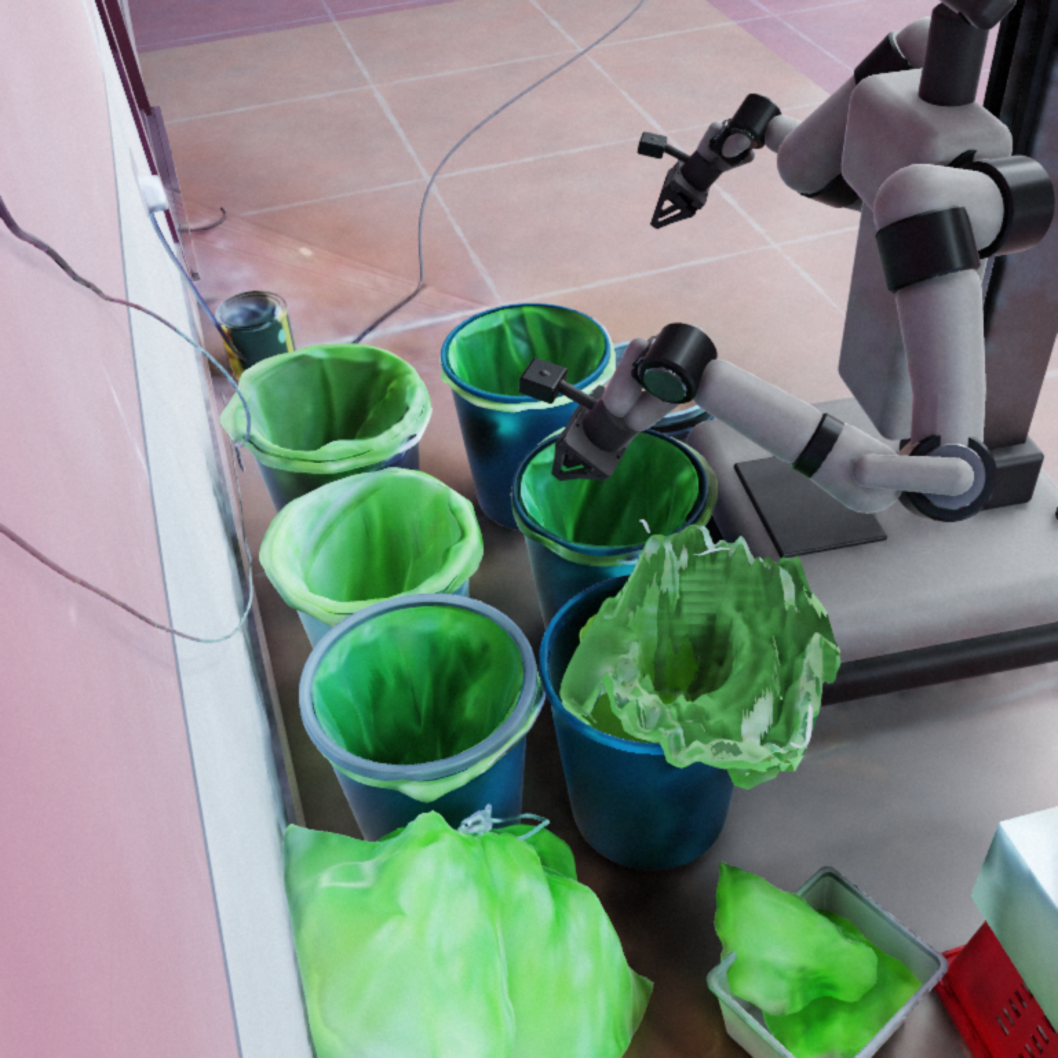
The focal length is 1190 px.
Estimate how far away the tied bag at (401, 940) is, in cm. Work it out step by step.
Real size ≈ 18.7 cm
Opposite edges: (296, 951), (502, 930)
Size in pixels = √((502 − 296)² + (951 − 930)²) = 207 px
Depth = focal length × real size / size in pixels = 1190 × 18.7 / 207 = 107.5 cm
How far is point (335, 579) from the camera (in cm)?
163.6
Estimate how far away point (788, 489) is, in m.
1.659
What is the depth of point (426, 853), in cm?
109.5
